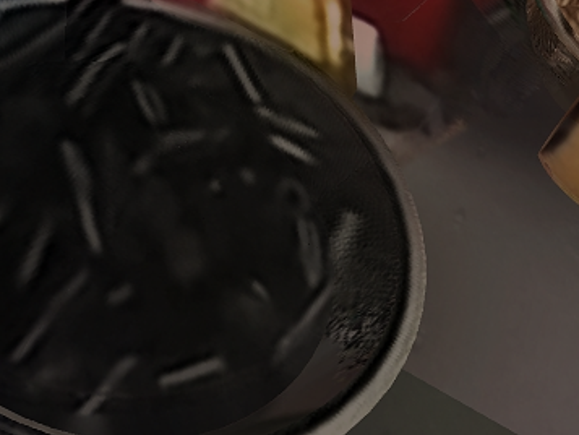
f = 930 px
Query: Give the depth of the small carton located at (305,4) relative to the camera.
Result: It's about 0.389 metres away.
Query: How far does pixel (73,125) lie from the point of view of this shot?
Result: Roughly 0.334 metres.
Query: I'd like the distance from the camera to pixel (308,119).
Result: It's roughly 0.362 metres from the lens.
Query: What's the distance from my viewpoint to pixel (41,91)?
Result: It's roughly 0.340 metres from the lens.
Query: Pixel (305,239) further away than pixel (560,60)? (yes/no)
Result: no
